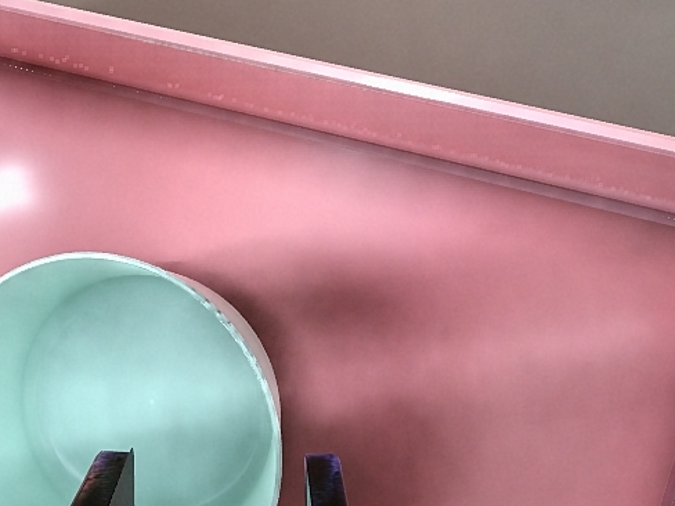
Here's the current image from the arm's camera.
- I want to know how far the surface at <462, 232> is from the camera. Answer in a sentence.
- From the viewpoint of this photo, the surface at <462, 232> is 24.5 centimeters away.
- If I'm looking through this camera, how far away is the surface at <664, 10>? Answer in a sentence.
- From the viewpoint of this photo, the surface at <664, 10> is 23.2 centimeters away.
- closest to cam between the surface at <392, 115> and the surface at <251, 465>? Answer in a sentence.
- Looking at the surface at <392, 115> and the surface at <251, 465>, the camera sits closer to the surface at <392, 115>.
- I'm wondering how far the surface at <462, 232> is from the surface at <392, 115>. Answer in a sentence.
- Measured in 3D, the distance from the surface at <392, 115> to the surface at <462, 232> is 8.1 centimeters.
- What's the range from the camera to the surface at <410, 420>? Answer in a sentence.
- The surface at <410, 420> is at a depth of 25.4 centimeters.
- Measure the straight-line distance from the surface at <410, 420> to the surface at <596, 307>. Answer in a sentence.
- The straight-line distance between the surface at <410, 420> and the surface at <596, 307> is 7.3 centimeters.
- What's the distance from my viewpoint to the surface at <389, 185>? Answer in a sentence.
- The picture puts the surface at <389, 185> at a depth of 24.7 centimeters.
